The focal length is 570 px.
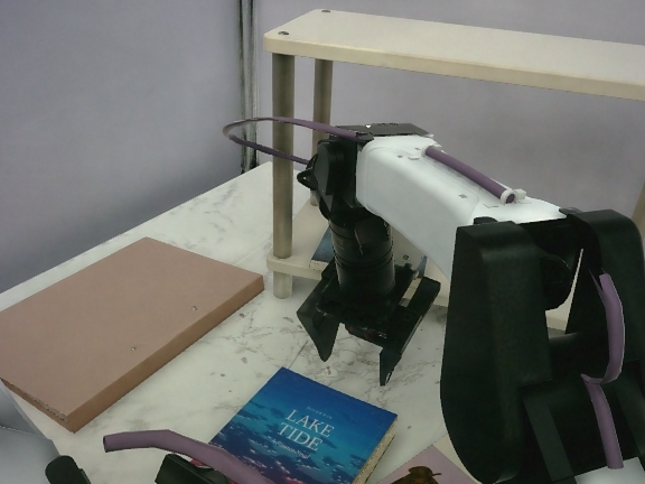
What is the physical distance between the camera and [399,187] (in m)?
0.39

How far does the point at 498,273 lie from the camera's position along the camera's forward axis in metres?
0.25

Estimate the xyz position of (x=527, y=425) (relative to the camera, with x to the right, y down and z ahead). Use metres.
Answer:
(0.094, 0.084, 0.257)

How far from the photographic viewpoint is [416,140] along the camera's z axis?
0.43 metres

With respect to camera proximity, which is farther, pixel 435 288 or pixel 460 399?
pixel 435 288

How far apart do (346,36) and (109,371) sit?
1.483 ft

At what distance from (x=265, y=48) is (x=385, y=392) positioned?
0.41m

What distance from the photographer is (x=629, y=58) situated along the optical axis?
612mm

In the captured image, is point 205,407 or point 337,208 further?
point 205,407

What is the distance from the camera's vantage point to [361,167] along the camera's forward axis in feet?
1.41

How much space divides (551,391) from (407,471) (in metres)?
0.34

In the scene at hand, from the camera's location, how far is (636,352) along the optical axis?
10.74 inches

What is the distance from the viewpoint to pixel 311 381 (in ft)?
2.08

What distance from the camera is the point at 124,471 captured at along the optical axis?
0.56 metres

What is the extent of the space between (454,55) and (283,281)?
368mm

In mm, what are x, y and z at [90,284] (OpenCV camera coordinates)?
(-318, 58, 807)

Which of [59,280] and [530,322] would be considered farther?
[59,280]
